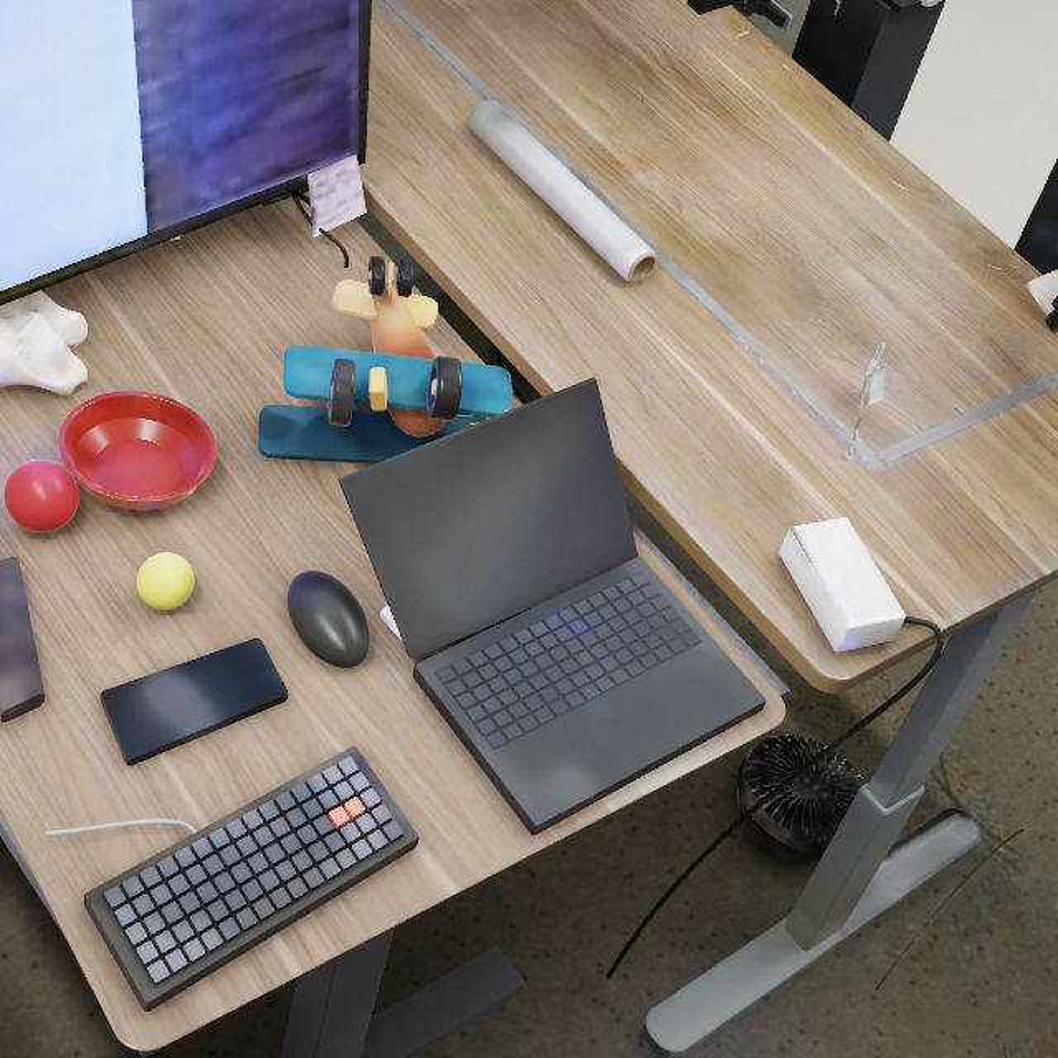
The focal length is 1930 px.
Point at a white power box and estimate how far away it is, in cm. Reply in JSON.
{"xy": [817, 552], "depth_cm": 202.3}
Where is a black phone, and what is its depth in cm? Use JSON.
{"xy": [205, 693], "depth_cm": 184.6}
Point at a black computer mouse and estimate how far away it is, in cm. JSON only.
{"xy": [323, 629], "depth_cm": 190.0}
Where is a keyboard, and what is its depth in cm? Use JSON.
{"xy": [169, 901], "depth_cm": 168.2}
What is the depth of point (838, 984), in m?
2.753
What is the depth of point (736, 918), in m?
2.795
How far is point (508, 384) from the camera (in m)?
2.096
